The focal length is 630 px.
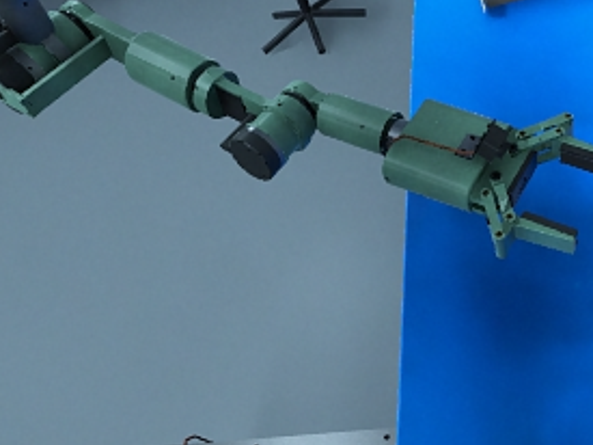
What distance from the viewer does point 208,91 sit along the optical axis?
69.8 cm

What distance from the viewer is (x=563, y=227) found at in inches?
19.43

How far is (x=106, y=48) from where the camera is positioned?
79.2 centimetres

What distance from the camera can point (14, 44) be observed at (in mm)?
757

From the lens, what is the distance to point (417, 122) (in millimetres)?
599

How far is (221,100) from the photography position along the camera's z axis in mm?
715
